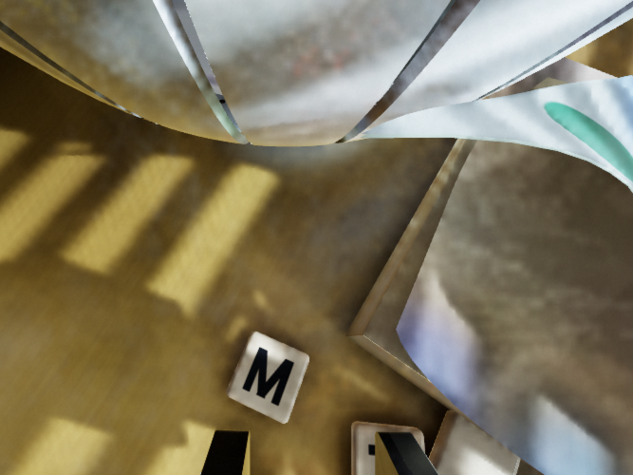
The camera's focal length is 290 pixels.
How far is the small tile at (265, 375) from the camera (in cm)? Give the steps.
Actual size ≈ 1.9 cm
Endpoints: (237, 363), (298, 389)
Size in pixels = √((298 − 237)² + (389 − 363)²) = 66 px
Depth = focal length × actual size ÷ size in pixels = 290 × 1.9 ÷ 66 = 8.3 cm
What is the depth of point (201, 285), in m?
0.10
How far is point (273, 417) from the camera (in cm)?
7.9
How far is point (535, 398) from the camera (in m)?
0.06
